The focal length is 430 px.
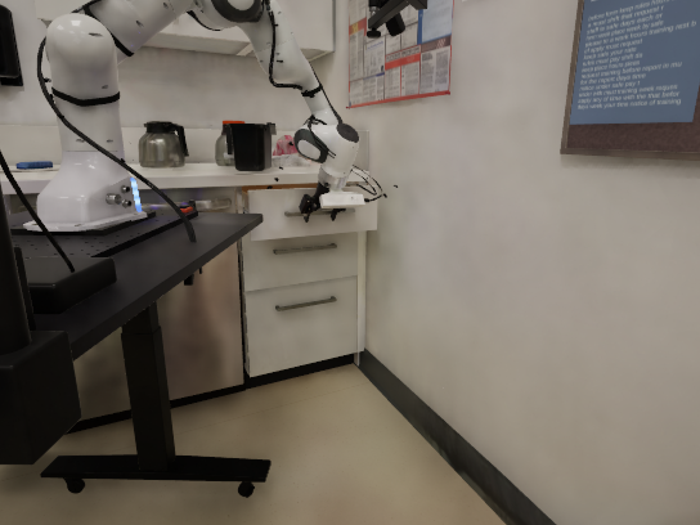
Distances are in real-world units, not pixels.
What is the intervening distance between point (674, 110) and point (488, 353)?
0.703 m

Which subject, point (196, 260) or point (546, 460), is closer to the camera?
point (196, 260)

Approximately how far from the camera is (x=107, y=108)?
87.3 centimetres

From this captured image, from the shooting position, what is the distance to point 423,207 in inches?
52.31

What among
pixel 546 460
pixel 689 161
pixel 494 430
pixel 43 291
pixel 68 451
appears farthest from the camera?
pixel 68 451

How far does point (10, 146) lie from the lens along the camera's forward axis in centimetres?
168.1

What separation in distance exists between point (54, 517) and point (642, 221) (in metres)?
1.568

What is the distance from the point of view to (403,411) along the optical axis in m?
1.605

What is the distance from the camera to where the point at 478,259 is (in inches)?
44.38

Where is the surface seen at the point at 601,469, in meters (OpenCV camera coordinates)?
(0.510, 0.417, 0.864)

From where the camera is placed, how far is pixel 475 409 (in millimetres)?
1217

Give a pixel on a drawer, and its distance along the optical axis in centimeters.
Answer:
(304, 324), 172.0 centimeters

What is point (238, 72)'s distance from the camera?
194.5 centimetres

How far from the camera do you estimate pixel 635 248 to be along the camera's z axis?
0.741m

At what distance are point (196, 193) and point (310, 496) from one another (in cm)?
97.9

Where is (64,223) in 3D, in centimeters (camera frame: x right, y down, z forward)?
(-53.0, -7.5, 82.9)

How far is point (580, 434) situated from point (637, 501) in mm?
141

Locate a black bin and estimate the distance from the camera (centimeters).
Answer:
(257, 157), 152.5 centimeters

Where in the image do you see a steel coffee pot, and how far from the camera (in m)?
(162,140), 1.623 m

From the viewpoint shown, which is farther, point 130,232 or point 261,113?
point 261,113
